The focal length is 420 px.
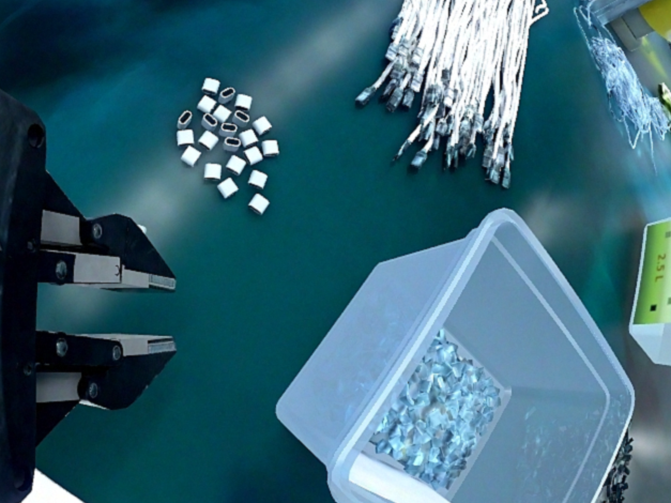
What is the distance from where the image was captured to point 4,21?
211 millimetres

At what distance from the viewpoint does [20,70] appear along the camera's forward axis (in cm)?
21.6

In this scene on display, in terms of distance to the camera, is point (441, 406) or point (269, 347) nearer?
point (269, 347)

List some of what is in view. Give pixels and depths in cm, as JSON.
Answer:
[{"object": "clear bin", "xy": [406, 298], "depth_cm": 22.5}]

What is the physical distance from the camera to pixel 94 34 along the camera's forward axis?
24.1 cm

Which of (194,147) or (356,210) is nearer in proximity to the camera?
(194,147)

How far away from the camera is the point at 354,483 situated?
0.169 m

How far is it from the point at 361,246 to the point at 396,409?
0.385 ft

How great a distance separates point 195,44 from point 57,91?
104mm

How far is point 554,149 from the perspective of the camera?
1.404ft

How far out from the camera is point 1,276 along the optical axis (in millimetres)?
62

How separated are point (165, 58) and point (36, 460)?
28.0 centimetres

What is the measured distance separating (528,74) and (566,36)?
0.164 m

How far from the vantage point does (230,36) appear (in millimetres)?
284

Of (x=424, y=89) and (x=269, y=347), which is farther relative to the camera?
(x=424, y=89)

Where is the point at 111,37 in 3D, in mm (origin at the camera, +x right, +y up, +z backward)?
(-157, 154, -246)

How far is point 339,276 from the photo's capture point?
0.295 meters

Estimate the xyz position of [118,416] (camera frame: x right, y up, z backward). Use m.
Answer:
(-0.132, -0.099, -0.220)
